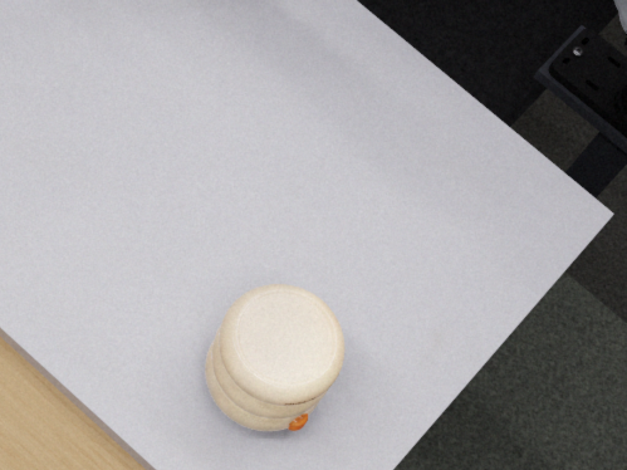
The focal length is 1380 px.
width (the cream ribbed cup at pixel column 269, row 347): 101 mm.
